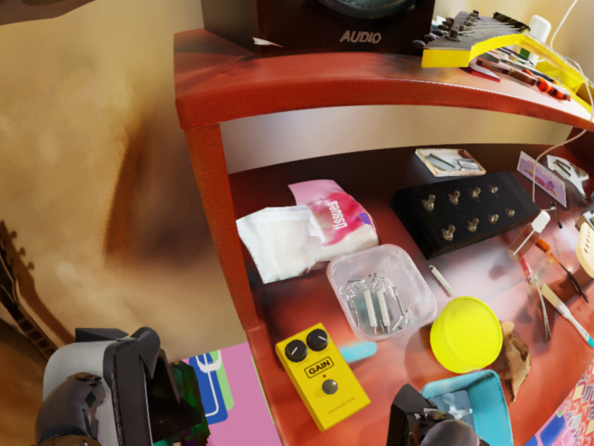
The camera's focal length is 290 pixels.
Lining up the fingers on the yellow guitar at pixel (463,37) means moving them 0.15 m to the right and 0.24 m up.
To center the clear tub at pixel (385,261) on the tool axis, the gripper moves 0.14 m to the right and 0.09 m up.
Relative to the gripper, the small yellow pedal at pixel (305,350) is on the right.
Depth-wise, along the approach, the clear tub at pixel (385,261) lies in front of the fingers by 0.26 m.
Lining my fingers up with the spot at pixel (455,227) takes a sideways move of 0.28 m to the right.
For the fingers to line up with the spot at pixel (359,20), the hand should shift 0.06 m to the right.
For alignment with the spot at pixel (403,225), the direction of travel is right.
